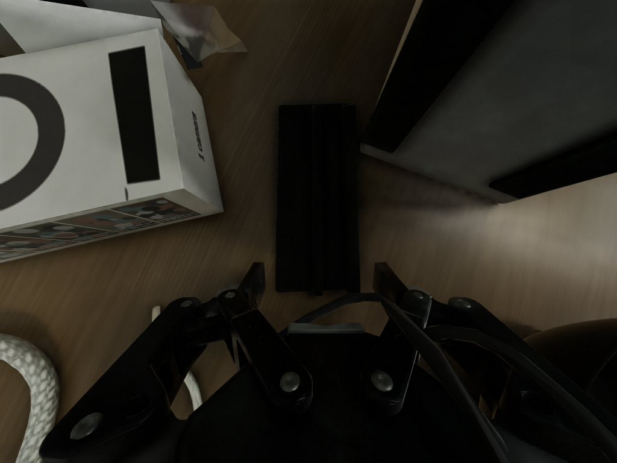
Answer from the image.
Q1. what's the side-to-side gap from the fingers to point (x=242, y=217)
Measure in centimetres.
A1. Left 6.4 centimetres

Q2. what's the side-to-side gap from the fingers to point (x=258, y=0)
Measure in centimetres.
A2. Left 5.7 centimetres

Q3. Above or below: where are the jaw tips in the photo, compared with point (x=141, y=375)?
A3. Above

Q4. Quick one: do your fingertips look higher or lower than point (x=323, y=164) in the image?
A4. Lower

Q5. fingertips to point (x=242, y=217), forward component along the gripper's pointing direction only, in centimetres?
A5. 2.7 centimetres

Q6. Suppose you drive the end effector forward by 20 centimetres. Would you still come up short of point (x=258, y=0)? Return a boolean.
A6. False

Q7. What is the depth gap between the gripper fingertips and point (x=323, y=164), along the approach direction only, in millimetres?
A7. 40 millimetres

